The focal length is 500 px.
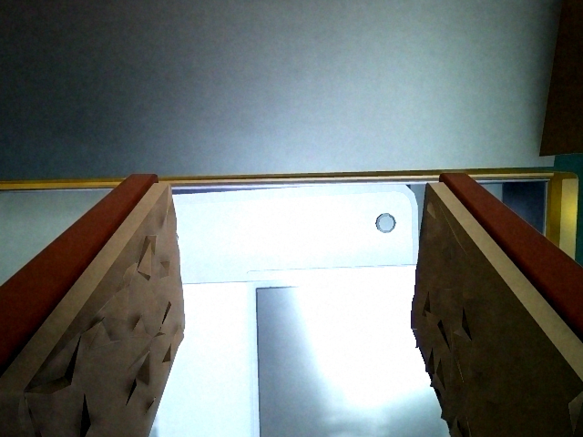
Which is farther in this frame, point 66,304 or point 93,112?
point 93,112

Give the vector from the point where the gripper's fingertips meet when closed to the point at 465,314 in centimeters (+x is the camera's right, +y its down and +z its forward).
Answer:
(1.6, 0.4, -1.9)

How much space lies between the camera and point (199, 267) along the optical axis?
0.171m

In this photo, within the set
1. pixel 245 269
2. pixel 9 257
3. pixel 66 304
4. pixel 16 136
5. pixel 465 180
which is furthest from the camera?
pixel 245 269

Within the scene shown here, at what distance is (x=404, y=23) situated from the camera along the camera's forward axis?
0.126m

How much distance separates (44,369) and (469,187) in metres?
0.048

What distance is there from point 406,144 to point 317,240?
5.3 cm

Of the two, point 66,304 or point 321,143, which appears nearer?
point 66,304

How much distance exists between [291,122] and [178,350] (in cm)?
8.0

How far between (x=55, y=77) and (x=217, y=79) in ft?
0.128

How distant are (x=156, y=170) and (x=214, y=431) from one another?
0.088m

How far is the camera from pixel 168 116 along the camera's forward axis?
126mm

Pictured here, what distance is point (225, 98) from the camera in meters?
0.127

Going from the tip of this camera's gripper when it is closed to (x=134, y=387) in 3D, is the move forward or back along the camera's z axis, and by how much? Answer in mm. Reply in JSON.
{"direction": "back", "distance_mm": 21}

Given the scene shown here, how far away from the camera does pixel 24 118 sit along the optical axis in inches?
4.82

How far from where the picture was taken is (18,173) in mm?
126

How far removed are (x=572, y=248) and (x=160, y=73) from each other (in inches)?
4.93

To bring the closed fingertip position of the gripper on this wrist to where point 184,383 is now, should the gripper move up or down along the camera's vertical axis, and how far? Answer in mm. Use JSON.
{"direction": "down", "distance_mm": 47}

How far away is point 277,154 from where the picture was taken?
5.21 inches

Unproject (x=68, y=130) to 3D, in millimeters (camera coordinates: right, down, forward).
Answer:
(-56, -22, 125)

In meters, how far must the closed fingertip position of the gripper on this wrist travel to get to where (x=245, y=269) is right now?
0.107

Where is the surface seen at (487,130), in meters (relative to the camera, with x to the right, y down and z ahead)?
(0.054, -0.024, 0.137)

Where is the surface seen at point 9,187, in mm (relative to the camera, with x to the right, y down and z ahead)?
(-72, -8, 127)

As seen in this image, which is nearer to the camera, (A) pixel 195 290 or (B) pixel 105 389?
(B) pixel 105 389

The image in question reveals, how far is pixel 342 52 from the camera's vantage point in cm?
12.7

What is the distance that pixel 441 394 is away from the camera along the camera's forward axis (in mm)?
57

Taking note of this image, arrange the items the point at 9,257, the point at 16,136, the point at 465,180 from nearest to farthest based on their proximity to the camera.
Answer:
the point at 465,180 → the point at 16,136 → the point at 9,257
